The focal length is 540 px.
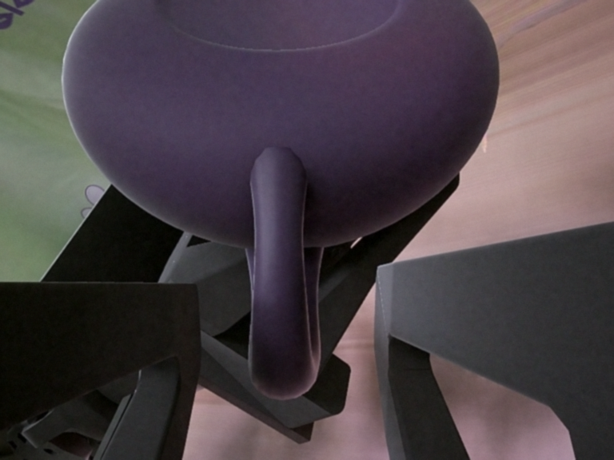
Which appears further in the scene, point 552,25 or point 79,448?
point 552,25

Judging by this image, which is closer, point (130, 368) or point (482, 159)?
point (130, 368)

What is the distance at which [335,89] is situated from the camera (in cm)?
9.0

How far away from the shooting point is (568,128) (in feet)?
0.900

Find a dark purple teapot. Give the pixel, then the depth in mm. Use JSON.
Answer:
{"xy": [336, 84], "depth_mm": 91}

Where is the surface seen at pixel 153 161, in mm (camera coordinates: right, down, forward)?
(-26, -12, 92)

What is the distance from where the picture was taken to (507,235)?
0.278m

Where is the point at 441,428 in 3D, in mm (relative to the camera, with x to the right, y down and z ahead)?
(17, 25, 67)

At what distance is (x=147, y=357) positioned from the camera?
0.062 meters

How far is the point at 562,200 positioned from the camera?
0.263 m

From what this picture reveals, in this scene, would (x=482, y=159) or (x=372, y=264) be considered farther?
(x=482, y=159)

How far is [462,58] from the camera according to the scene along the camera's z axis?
101 millimetres

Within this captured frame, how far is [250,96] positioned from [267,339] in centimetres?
4.0

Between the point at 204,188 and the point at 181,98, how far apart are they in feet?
0.051

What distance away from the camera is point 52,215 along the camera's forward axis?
2.153 ft

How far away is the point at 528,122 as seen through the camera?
293 mm

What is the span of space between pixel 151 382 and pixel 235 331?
0.082m

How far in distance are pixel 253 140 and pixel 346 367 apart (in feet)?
0.379
